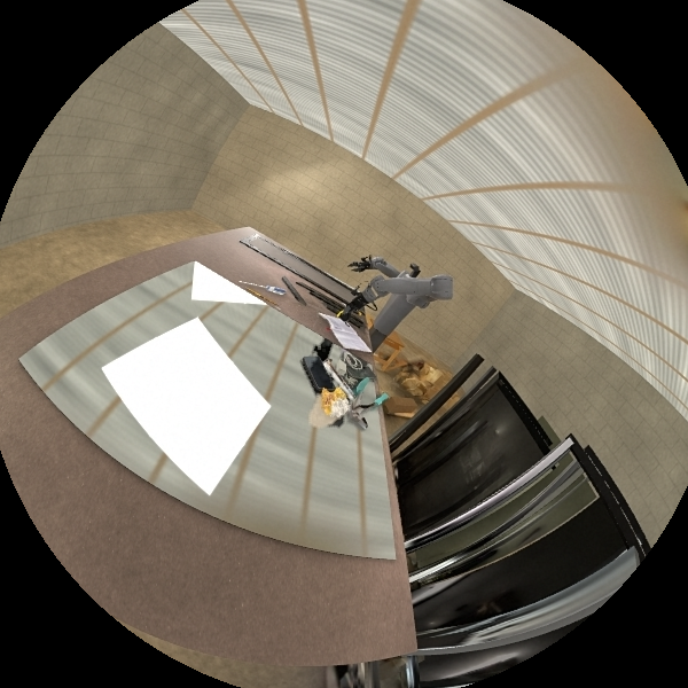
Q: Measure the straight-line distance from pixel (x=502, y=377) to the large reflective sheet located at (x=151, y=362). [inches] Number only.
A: 74.2
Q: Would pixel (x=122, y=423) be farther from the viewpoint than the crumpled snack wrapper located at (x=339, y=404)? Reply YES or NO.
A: NO
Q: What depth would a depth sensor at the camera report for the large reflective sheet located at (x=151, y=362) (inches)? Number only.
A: 20.2
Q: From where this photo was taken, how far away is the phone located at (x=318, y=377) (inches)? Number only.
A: 34.8
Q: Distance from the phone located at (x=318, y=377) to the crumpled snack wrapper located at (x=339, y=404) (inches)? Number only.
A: 5.2
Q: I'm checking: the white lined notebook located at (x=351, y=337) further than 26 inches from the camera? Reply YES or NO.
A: YES
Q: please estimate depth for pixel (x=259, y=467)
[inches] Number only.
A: 19.7
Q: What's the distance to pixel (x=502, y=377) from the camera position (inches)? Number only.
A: 59.7
